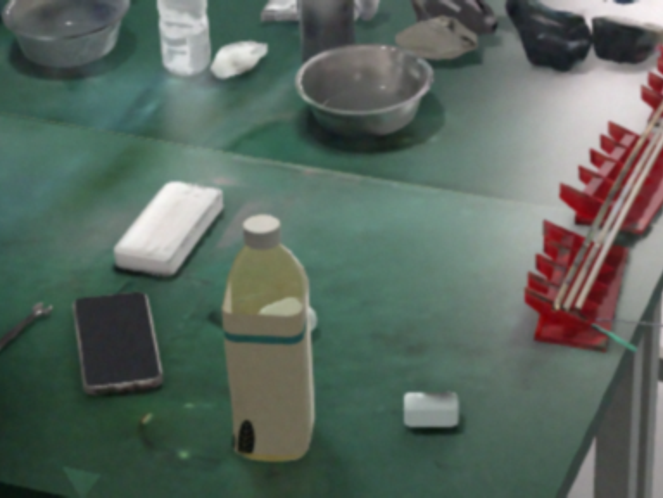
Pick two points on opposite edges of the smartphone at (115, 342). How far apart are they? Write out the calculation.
Physical size: about 7.5 cm
Edge pixels: (77, 348), (154, 337)
Apparent size = sqrt((154 - 77)^2 + (348 - 337)^2) = 78 px
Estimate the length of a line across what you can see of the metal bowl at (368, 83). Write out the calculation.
Physical size: about 14.5 cm
Edge pixels: (297, 89), (426, 89)
Apparent size = 426 - 297 = 129 px
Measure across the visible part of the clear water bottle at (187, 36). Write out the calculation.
Physical size: about 5.7 cm
Edge pixels: (160, 38), (208, 35)
Apparent size = sqrt((208 - 160)^2 + (38 - 35)^2) = 48 px
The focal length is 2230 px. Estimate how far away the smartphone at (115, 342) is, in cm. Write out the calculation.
Depth = focal length * physical size / apparent size = 2230 * 7.5 / 78 = 214.4 cm
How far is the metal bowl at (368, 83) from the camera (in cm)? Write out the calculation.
Depth = focal length * physical size / apparent size = 2230 * 14.5 / 129 = 250.7 cm
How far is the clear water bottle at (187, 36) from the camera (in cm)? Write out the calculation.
Depth = focal length * physical size / apparent size = 2230 * 5.7 / 48 = 264.8 cm
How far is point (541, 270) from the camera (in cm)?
223.7
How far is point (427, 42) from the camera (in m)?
2.642
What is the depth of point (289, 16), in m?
2.759
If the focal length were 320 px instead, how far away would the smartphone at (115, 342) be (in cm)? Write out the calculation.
Depth = focal length * physical size / apparent size = 320 * 7.5 / 78 = 30.8 cm
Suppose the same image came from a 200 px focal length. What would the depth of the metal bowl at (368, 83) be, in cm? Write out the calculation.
Depth = focal length * physical size / apparent size = 200 * 14.5 / 129 = 22.5 cm
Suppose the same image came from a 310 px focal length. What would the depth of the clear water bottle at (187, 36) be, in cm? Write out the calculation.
Depth = focal length * physical size / apparent size = 310 * 5.7 / 48 = 36.8 cm
